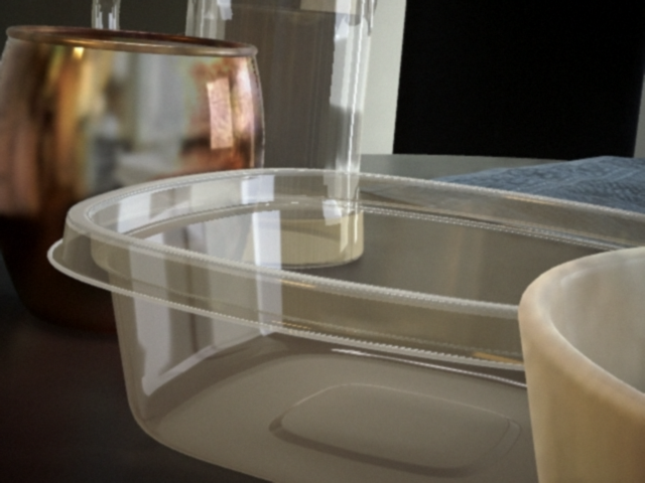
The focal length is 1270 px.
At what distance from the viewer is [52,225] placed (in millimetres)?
407

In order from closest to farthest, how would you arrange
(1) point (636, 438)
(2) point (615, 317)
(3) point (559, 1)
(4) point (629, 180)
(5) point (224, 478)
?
(1) point (636, 438), (2) point (615, 317), (5) point (224, 478), (4) point (629, 180), (3) point (559, 1)

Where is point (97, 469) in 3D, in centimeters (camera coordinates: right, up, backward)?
(-5.6, -5.6, -31.3)

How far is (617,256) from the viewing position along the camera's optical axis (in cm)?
22.2

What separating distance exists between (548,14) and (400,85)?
0.292m

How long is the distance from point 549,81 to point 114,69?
1955mm

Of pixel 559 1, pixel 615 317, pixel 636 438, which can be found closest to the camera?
pixel 636 438

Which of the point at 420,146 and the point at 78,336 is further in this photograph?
the point at 420,146

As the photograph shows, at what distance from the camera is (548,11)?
7.406ft

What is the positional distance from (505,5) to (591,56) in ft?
0.585

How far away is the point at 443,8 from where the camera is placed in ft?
7.459

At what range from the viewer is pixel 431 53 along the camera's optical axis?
2.290 meters

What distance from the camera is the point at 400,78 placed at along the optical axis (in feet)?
7.609

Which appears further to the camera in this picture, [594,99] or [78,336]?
[594,99]

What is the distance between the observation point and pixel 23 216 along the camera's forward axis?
41.2 centimetres

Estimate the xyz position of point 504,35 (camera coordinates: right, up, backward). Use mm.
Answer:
(326, 369, -2272)

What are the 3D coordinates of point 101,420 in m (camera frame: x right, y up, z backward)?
(-0.061, -0.049, -0.348)

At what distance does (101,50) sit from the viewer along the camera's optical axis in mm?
398

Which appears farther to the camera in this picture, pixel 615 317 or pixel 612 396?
pixel 615 317

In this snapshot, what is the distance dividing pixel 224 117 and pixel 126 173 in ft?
0.124

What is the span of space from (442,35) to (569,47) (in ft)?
0.744

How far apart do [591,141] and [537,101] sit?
121 mm

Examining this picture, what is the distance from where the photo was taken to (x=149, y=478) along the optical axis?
310 mm
